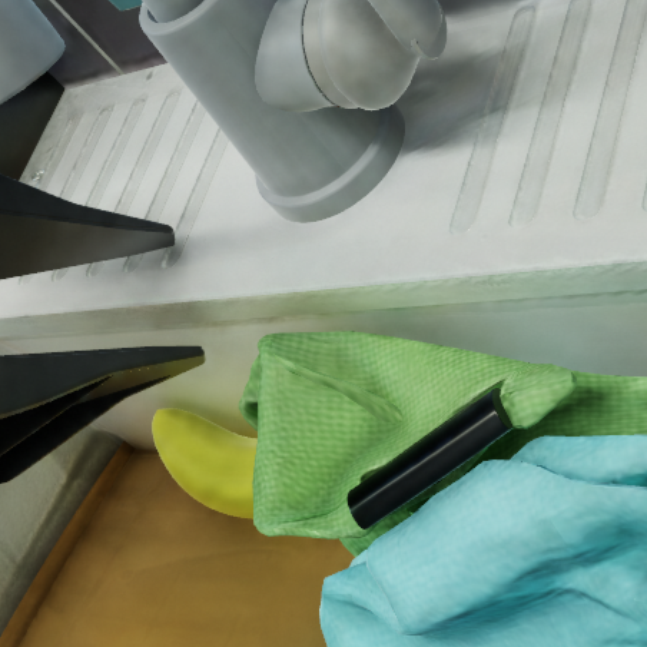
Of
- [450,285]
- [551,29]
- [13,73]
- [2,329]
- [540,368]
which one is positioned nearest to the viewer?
[13,73]

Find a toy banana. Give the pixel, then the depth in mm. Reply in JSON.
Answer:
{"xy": [212, 451], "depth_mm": 448}

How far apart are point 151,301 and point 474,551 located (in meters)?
0.15

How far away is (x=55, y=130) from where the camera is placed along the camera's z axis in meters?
0.50

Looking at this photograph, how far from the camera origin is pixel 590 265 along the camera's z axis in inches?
12.03

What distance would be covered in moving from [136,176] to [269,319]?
9.4 centimetres

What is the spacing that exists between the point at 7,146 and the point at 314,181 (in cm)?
17.7

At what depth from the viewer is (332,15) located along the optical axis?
317mm

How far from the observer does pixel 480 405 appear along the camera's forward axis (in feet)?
0.97

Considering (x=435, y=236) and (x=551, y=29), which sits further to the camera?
(x=551, y=29)

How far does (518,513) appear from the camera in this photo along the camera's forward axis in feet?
0.93

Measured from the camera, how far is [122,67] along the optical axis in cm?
49.1

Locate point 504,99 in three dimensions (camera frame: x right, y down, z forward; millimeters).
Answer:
(52, -64, 360)

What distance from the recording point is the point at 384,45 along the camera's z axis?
1.048 feet

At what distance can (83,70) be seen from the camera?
50.0 centimetres

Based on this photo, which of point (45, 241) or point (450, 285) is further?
point (45, 241)

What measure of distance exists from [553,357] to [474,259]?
0.05 meters

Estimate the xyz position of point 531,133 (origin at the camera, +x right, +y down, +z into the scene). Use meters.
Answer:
(0.057, -0.052, 0.344)

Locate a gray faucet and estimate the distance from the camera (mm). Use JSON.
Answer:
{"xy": [387, 2], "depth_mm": 309}
